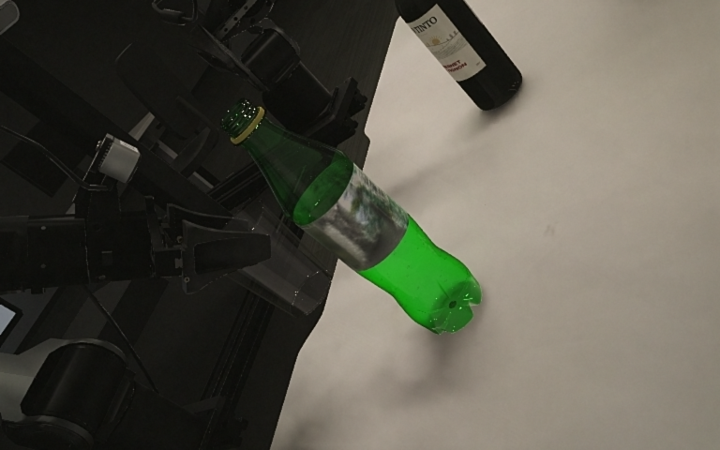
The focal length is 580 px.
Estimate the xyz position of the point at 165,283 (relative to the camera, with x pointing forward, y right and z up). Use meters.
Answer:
(1.185, -0.396, -0.119)

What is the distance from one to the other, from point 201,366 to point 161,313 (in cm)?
31.6

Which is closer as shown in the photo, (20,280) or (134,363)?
(20,280)

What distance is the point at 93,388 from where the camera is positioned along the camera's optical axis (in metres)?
0.532

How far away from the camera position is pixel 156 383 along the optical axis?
0.904 m

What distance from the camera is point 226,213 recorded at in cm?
83.4

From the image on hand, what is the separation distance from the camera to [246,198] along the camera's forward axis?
3.830ft

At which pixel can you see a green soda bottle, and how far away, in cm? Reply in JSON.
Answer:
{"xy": [440, 290], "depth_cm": 45.2}

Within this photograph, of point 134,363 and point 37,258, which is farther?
point 134,363

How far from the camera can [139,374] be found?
98.3 centimetres

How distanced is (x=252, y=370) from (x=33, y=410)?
498 mm

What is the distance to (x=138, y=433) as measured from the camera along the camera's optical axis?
1.789 ft

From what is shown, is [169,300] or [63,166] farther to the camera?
[169,300]

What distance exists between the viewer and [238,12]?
1.932ft

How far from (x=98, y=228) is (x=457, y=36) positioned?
396 millimetres

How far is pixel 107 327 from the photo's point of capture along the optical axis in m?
1.072

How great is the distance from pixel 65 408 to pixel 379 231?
32.6cm

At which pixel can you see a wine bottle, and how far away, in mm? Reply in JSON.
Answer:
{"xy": [471, 67], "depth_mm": 627}

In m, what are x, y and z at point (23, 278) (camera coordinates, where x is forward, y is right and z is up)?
(0.430, -0.248, -0.040)
